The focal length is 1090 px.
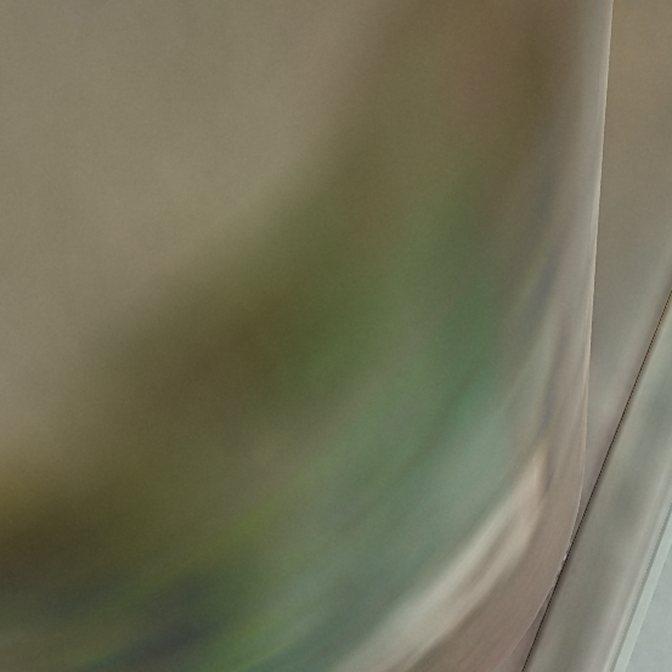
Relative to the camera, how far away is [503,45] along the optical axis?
0.286ft

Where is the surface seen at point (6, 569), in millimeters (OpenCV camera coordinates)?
(-24, 17, 82)

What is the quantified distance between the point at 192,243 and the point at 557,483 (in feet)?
0.467

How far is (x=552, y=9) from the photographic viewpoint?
0.092 m

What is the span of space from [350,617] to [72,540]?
0.205ft

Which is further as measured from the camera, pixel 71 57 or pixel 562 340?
pixel 562 340

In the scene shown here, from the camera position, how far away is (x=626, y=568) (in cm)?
27.3

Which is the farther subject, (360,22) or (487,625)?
(487,625)

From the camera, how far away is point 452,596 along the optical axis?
0.559ft

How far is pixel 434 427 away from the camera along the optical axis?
110 mm

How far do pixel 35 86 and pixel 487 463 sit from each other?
0.087 meters

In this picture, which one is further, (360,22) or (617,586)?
(617,586)

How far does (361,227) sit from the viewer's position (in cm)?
8.1

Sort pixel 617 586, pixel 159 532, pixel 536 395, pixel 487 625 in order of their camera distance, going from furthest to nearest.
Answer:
pixel 617 586, pixel 487 625, pixel 536 395, pixel 159 532

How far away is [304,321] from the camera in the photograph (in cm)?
8.1

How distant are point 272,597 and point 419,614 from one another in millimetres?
55

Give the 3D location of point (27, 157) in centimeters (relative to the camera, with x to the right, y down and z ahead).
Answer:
(-1.9, -1.1, 6.8)

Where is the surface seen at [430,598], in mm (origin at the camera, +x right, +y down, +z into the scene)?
(14, 39, 160)

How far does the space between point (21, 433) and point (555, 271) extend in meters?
0.070

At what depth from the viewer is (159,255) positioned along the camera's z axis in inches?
2.90

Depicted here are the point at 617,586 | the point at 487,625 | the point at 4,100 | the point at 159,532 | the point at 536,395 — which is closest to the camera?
the point at 4,100

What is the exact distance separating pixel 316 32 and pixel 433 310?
0.090ft

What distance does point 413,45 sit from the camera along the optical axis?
0.080m
